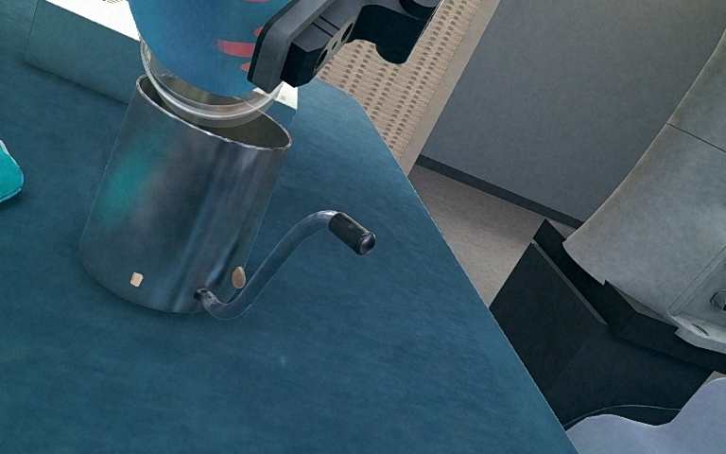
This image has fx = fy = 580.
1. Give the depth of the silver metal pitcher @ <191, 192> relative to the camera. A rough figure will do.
It's roughly 21 cm from the lens.
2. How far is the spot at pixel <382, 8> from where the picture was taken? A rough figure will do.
17 cm or so.
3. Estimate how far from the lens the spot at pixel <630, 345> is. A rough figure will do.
49 cm, roughly.
